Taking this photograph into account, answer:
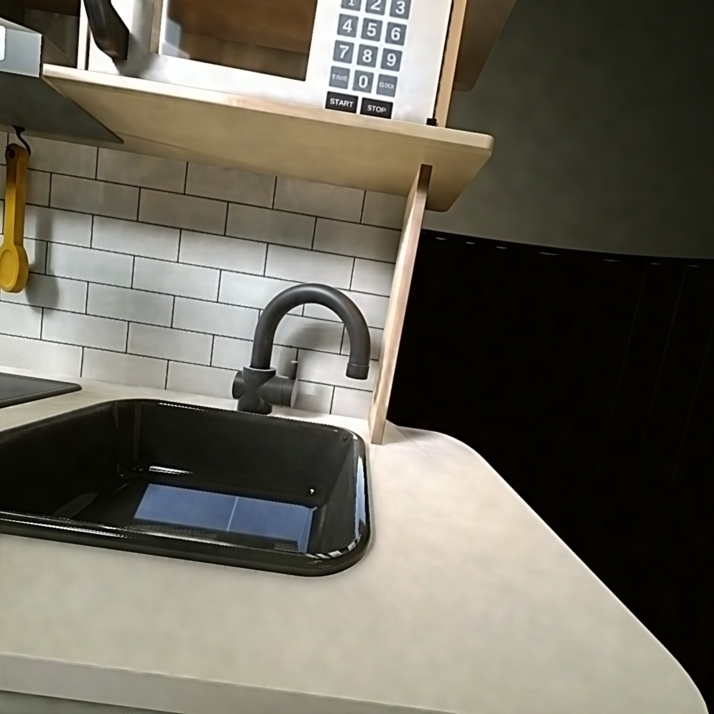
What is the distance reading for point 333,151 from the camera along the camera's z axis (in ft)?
0.869

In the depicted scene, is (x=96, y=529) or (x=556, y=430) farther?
(x=556, y=430)

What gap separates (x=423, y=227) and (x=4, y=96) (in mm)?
1505

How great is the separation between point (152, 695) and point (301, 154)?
1.125ft

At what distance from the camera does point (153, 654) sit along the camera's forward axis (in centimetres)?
9.0

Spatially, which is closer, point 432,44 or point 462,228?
point 432,44

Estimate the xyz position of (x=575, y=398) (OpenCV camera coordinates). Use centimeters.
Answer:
(79.4, 15.1, 109.4)

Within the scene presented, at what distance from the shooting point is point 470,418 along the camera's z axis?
45.08 inches

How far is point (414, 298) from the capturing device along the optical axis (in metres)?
1.063

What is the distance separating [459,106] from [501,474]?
172.9 cm

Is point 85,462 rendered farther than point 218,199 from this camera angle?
No

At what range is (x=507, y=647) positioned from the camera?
0.109m

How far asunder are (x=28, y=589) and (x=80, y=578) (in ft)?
0.044

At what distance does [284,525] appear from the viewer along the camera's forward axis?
0.794ft

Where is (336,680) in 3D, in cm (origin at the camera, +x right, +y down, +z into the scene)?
(-0.6, 9.8, 9.1)

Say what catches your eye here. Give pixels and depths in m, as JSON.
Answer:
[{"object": "faucet", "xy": [251, 396], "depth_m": 0.308}, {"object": "tap spout", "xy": [290, 294], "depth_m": 0.294}, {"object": "yellow spoon", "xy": [18, 169], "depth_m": 0.307}, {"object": "sink", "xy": [289, 526], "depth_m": 0.242}, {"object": "dark grey tap fixture", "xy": [290, 397], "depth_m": 0.310}]

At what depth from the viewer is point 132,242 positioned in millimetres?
338

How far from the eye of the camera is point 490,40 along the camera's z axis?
0.282m
